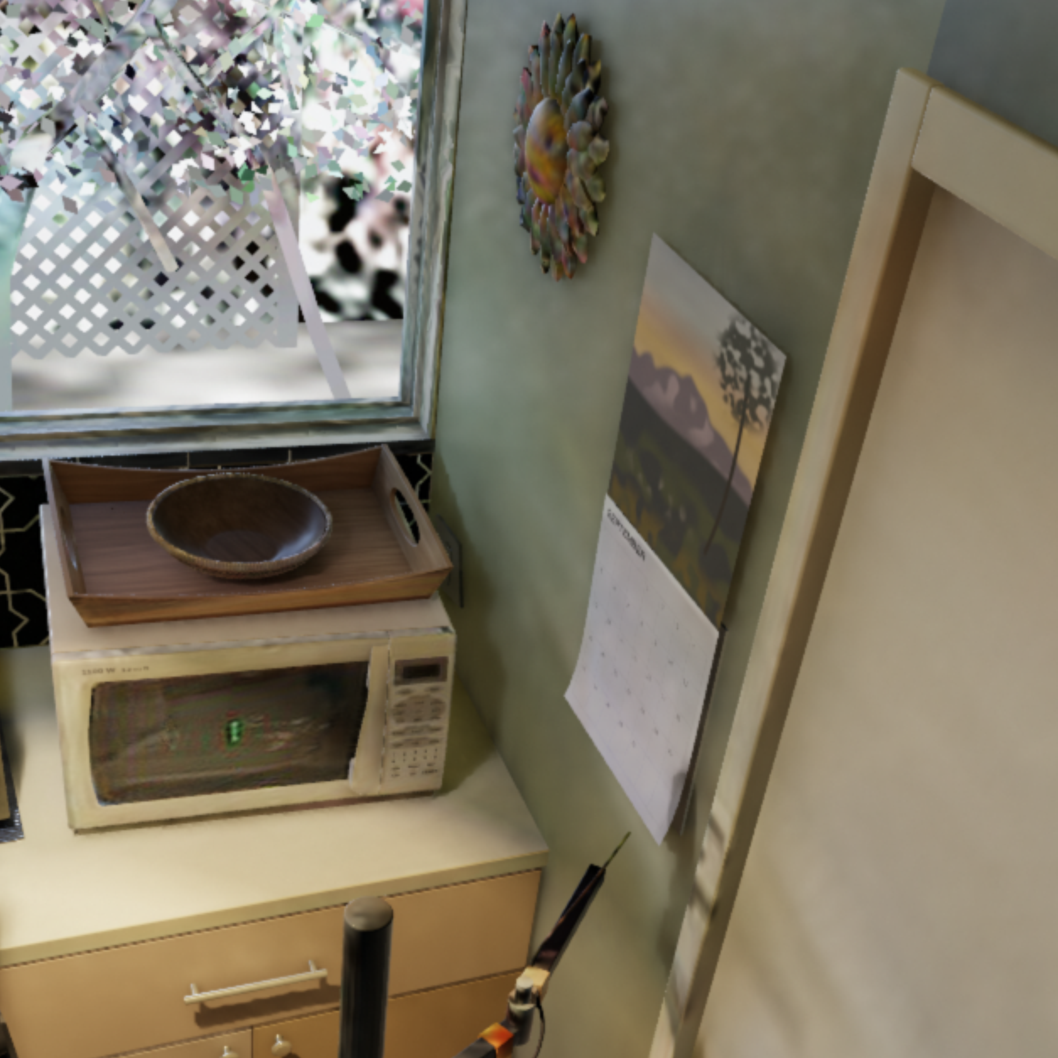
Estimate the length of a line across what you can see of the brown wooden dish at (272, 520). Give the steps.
Real size ≈ 24.8 cm
Edges: (146, 525), (331, 525)
Apparent size = 331 - 146 = 185 px
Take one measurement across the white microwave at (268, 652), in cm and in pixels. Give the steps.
Real size ≈ 51.8 cm
Edges: (52, 670), (456, 637)
Apparent size = √((456 - 52)² + (670 - 637)²) = 405 px
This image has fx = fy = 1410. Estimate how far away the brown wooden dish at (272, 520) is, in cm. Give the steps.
Depth = focal length · real size / apparent size = 1410 · 24.8 / 185 = 189.0 cm
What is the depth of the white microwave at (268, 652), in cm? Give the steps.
Depth = focal length · real size / apparent size = 1410 · 51.8 / 405 = 180.3 cm
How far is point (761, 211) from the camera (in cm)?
130.1
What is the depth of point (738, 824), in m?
1.489
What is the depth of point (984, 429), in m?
1.078
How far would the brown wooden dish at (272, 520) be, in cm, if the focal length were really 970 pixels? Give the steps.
Depth = focal length · real size / apparent size = 970 · 24.8 / 185 = 130.0 cm
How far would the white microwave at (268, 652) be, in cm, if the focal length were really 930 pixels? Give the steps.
Depth = focal length · real size / apparent size = 930 · 51.8 / 405 = 118.9 cm
